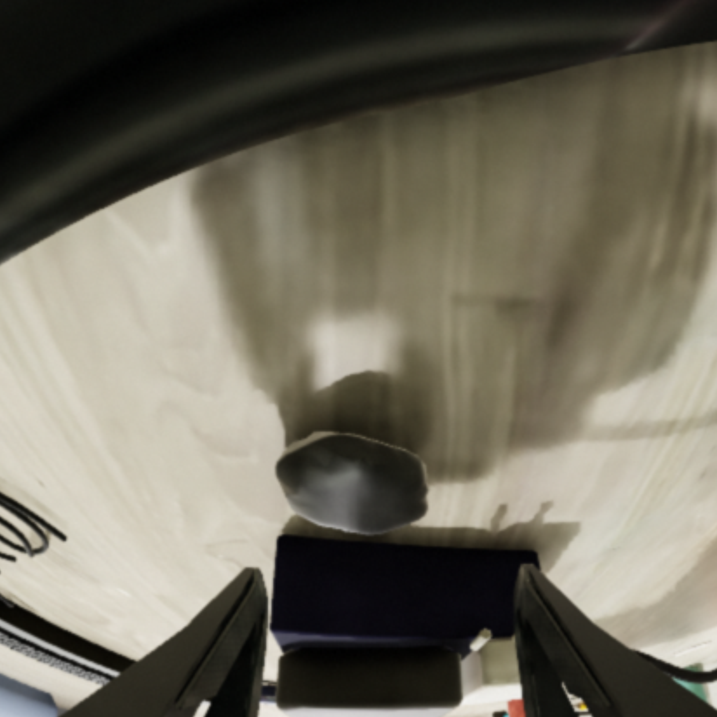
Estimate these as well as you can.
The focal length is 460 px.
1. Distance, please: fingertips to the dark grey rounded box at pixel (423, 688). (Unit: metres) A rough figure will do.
That's about 0.08 metres.
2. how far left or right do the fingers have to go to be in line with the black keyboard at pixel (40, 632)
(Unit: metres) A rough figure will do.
0.34 metres to the left to line up with the black keyboard at pixel (40, 632).
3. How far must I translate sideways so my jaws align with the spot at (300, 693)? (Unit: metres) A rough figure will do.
It's 0.04 metres to the left.
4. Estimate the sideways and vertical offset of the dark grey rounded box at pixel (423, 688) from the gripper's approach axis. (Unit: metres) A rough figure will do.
To line the gripper up with the dark grey rounded box at pixel (423, 688) in its own frame, it should move 0.01 metres to the right and 0.08 metres down.
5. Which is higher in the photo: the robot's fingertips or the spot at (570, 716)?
In the photo, the robot's fingertips appear higher than the spot at (570, 716).
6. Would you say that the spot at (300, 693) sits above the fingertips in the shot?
No.
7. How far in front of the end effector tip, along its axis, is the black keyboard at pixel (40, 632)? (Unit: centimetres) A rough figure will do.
Something like 10 centimetres.
